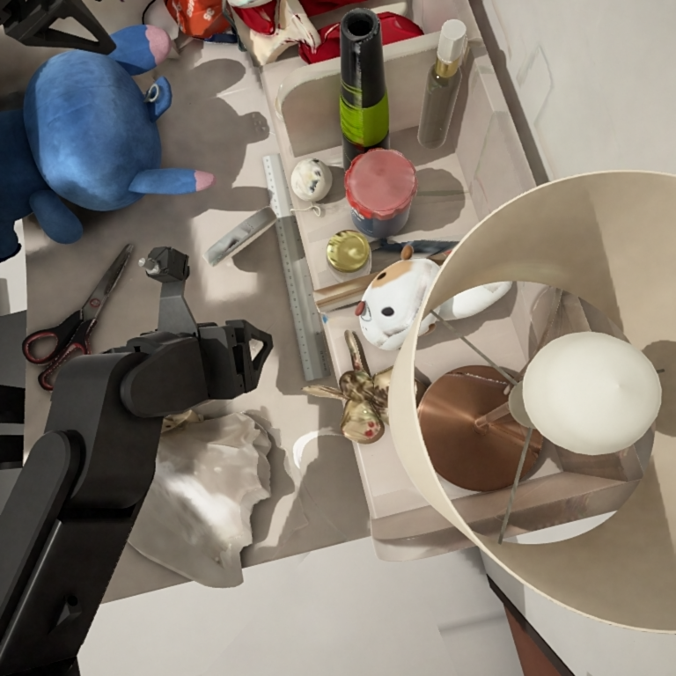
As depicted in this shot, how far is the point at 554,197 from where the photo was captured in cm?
21.2

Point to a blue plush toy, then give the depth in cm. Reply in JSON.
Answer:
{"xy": [103, 125], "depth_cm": 53.0}

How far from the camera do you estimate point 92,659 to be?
1.270 meters

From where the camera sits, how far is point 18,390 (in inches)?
38.42

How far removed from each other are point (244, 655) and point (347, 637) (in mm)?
262

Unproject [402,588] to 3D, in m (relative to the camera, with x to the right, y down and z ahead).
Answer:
(0.163, 0.630, 1.259)

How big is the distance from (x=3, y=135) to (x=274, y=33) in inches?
12.54

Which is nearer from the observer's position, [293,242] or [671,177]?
[671,177]

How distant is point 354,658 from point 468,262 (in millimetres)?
1281

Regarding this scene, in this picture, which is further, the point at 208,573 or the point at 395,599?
the point at 395,599

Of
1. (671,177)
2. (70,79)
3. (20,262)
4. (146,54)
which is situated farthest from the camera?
(20,262)

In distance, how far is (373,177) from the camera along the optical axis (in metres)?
0.459

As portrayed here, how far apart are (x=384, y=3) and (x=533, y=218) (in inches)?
17.33

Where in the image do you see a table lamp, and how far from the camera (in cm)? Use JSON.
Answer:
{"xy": [468, 442], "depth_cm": 45.1}

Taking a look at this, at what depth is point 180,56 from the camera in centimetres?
71.7

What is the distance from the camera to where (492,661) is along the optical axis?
121.5cm

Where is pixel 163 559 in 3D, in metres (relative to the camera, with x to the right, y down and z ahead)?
(-0.201, 0.255, 0.577)

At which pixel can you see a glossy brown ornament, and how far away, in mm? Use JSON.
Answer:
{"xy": [360, 406], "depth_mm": 479}

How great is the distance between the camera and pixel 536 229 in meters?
0.248

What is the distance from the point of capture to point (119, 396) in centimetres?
35.3

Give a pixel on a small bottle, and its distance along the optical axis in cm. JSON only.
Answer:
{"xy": [431, 117], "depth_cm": 48.3}
